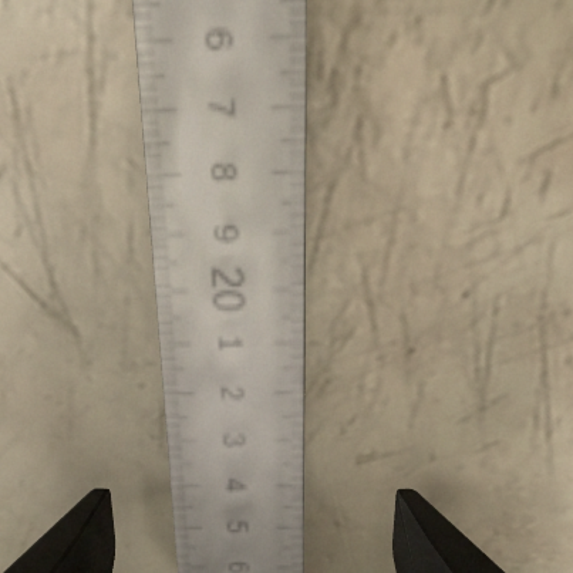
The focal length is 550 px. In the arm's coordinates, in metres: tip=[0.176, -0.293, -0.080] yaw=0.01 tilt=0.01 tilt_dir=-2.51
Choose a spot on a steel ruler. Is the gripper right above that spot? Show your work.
Steel ruler: at (245, 509)
Spot straight below the gripper: (252, 489)
Gap right in the image ≈ -0.001 m
Gap up in the image ≈ -0.004 m
Image right, in the arm's axes = (cos(yaw), sin(yaw)) = (cos(0.01), sin(0.01)) = (1.000, 0.010)
Image up, in the arm's axes = (-sin(yaw), cos(yaw)) = (-0.010, 1.000)
Move = gap right * image right + gap up * image up = -0.001 * (1.000, 0.010) + (-0.004) * (-0.010, 1.000) = (-0.001, -0.004) m
Target = tip + move = (0.176, -0.293) + (-0.001, -0.004) = (0.175, -0.297) m
Length of the move = sqrt((-0.001)^2 + (-0.004)^2) = 0.004 m
Lined up (within 0.02 m)? 0.004 < 0.02, so yes
